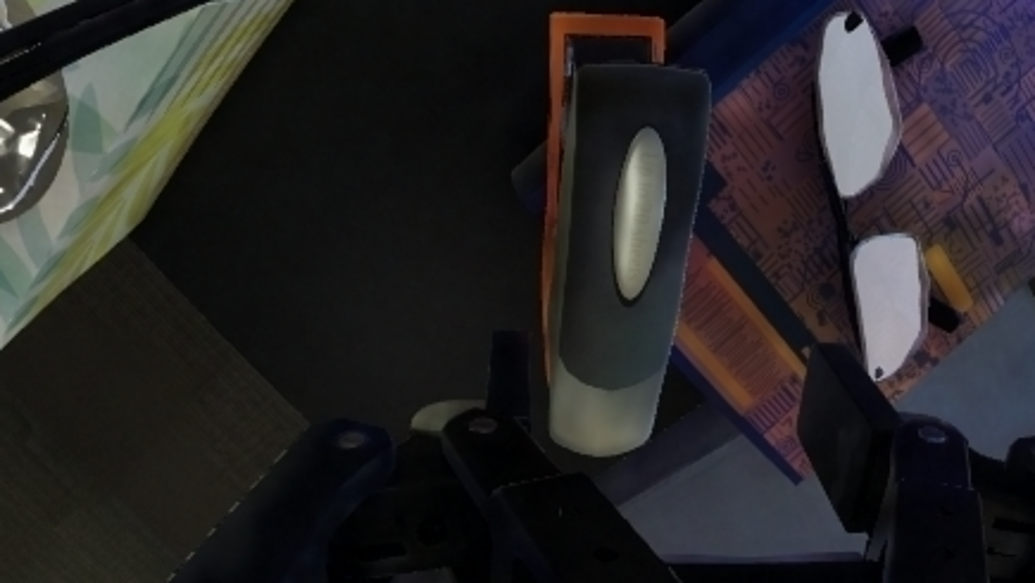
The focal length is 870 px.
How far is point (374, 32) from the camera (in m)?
0.302
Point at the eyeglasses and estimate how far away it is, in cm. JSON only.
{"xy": [874, 279], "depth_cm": 27.7}
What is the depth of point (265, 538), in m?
0.095
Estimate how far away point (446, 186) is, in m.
0.326
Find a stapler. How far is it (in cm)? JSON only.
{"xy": [600, 265], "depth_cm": 20.7}
